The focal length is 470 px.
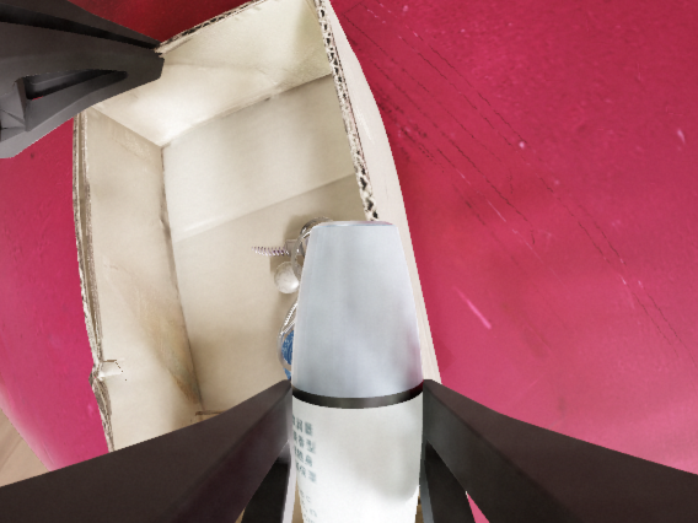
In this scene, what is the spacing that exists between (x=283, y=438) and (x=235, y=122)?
0.183 meters

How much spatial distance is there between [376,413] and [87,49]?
0.156 metres

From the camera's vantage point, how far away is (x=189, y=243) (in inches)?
8.69

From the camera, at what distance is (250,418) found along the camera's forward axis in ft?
0.203

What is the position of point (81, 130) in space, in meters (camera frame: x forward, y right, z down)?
(0.181, -0.119, -0.060)

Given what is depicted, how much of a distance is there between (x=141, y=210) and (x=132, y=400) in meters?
0.089

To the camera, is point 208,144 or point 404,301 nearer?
point 404,301

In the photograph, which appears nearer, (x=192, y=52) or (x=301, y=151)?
(x=192, y=52)

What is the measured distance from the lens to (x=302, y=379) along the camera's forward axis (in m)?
0.084

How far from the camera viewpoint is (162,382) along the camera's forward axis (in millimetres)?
186

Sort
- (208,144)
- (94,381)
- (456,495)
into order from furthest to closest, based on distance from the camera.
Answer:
(208,144)
(94,381)
(456,495)

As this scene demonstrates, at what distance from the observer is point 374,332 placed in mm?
81

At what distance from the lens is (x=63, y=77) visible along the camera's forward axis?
164 mm

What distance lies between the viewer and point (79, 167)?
0.175 m

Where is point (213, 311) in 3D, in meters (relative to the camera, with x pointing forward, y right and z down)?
(0.214, -0.064, 0.023)

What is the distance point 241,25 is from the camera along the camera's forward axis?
162 mm

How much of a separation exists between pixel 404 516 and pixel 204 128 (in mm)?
207

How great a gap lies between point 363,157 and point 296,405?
0.075 metres

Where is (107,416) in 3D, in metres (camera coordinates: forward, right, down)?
(0.150, -0.089, 0.056)

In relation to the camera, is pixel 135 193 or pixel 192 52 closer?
pixel 192 52

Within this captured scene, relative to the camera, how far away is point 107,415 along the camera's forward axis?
0.501ft

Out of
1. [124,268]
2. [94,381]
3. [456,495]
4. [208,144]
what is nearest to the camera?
[456,495]

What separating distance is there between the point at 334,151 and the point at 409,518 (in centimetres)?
15.5
